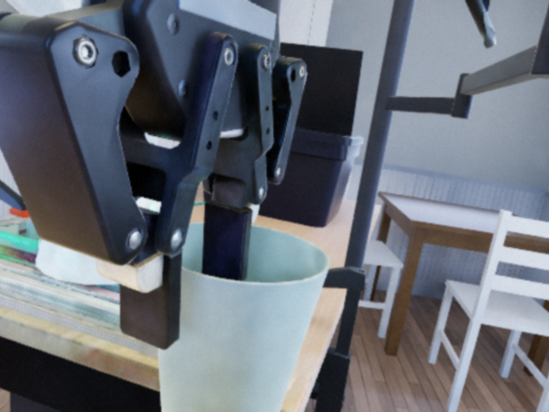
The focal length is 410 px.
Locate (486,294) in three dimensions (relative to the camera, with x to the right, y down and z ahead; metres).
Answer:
(0.848, 0.354, 1.583)

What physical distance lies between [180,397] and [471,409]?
1.959 meters

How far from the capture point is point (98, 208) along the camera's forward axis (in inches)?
3.74

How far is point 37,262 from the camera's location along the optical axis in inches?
19.16

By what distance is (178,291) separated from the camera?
140 mm

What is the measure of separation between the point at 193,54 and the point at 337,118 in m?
0.918

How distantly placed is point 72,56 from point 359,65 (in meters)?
0.935

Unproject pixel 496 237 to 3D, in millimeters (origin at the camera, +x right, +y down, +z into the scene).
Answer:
(863, 122, 1535)

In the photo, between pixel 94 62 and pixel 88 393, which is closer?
pixel 94 62

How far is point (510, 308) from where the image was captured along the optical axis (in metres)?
1.750

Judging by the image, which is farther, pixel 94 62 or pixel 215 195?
pixel 215 195

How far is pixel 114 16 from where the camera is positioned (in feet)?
0.317

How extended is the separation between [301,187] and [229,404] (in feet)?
2.768

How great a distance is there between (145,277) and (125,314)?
3.0cm

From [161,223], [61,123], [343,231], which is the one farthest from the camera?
[343,231]

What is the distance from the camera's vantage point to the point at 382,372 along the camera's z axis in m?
1.918

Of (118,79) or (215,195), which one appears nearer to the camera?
(118,79)

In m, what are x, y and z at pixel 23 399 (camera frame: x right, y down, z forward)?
(-0.301, 0.233, 0.501)

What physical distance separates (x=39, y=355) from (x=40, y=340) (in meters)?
0.034

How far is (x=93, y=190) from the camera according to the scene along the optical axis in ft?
0.303

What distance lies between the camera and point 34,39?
7.6cm

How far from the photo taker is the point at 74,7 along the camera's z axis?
1.351 ft

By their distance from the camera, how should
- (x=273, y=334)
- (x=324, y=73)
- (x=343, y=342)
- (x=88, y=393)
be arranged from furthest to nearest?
(x=324, y=73) → (x=343, y=342) → (x=88, y=393) → (x=273, y=334)
